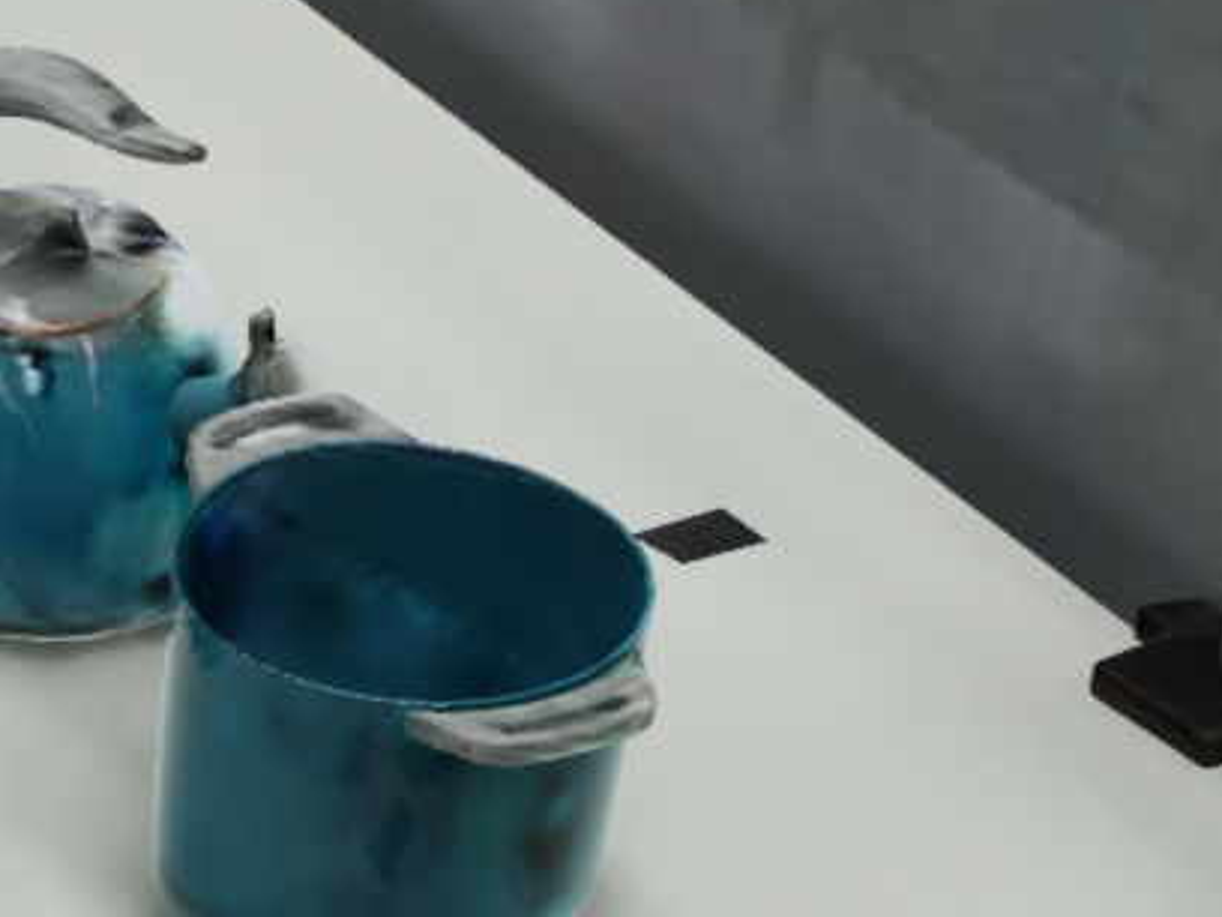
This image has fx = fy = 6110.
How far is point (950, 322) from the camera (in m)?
2.056
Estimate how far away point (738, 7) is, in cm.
211.3
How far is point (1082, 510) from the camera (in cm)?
202.3
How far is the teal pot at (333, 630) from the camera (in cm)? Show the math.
Real span ≈ 11.0 cm
Edge pixels: (164, 654), (643, 654)
Span in pixels = 643 - 164 = 479 px
Depth = focal length * real span / span in pixels = 6110 * 11.0 / 479 = 140.3 cm
